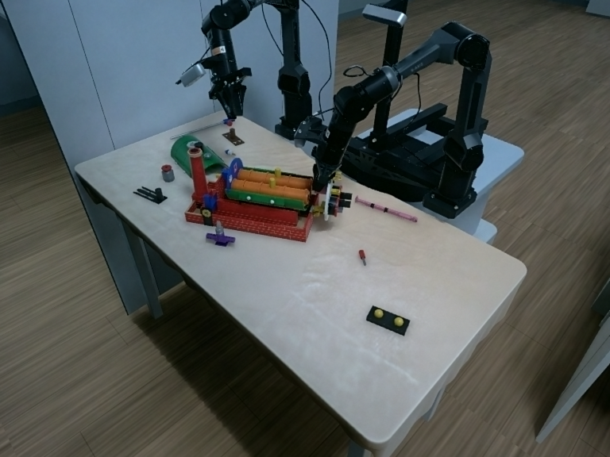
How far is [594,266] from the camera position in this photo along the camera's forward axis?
6.850 feet

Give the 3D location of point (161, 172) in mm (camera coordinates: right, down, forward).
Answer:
(-424, -166, 1268)

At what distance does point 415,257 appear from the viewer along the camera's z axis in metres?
1.053

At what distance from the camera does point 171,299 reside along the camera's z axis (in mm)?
1893

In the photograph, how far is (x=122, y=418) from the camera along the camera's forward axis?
1489mm

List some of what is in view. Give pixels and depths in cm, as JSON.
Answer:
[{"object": "purple bar", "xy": [219, 242], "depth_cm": 107.7}, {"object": "chimney", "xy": [199, 180], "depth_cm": 112.1}, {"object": "pink rod", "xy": [392, 211], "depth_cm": 116.9}, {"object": "black rectangular block", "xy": [383, 322], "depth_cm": 88.7}, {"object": "orange ribbed tube", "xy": [295, 194], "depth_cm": 104.8}]

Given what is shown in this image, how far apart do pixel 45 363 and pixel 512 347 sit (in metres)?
1.835

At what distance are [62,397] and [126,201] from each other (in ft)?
2.785

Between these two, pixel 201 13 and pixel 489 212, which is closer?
pixel 201 13

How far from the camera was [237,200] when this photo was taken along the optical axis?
1.143 m

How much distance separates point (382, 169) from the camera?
4.348ft

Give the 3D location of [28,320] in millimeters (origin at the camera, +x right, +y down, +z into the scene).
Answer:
(-1158, 387, 1795)

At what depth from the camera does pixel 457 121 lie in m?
1.026

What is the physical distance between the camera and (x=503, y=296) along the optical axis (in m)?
0.962

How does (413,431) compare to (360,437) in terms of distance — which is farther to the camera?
(413,431)

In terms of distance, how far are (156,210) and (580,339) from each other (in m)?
1.728

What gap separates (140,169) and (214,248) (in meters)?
0.454

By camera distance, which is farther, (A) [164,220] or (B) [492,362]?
(B) [492,362]
